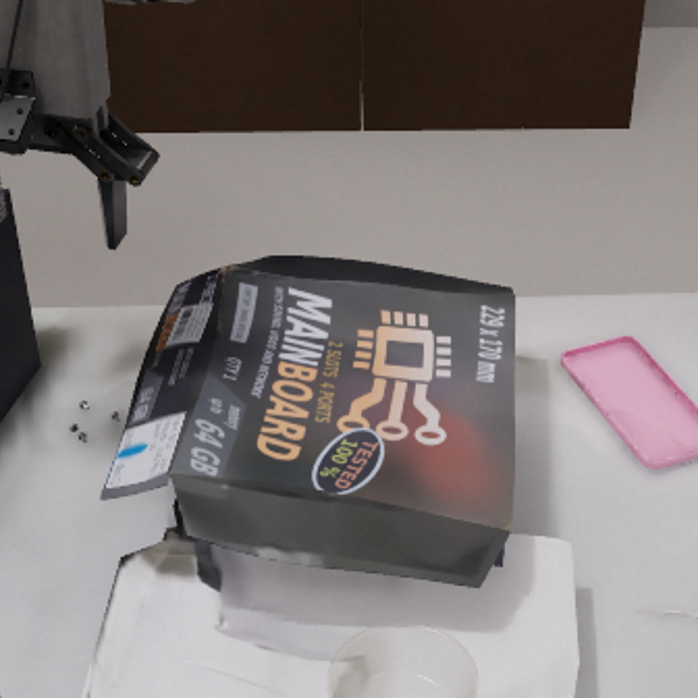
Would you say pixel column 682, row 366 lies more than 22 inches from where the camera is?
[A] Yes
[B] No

A

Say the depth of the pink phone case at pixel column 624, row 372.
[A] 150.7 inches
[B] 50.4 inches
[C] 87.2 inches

B

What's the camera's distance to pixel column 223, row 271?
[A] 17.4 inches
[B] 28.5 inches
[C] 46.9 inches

C

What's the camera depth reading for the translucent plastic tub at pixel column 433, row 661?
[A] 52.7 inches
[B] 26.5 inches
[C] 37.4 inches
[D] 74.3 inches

C

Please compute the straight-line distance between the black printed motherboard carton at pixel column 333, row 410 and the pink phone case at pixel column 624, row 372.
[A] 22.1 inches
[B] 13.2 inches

B

